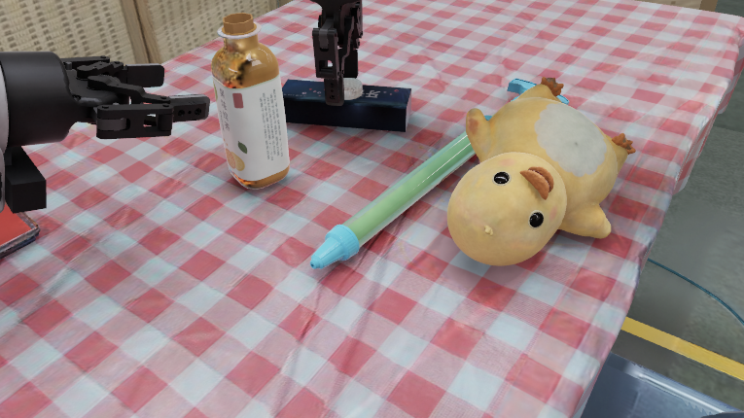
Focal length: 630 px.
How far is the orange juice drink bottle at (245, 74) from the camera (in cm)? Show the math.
Actual size ≈ 18.1 cm
Opposite edges: (237, 13), (262, 188)
Size in the image = √((262 - 237)² + (188 - 13)²) = 177 px
Distance from the camera = focal length · actual size / size in the image = 630 · 18.1 / 177 = 64.4 cm
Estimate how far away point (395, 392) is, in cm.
45.2
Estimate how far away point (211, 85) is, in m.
0.897
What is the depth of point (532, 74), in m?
0.860
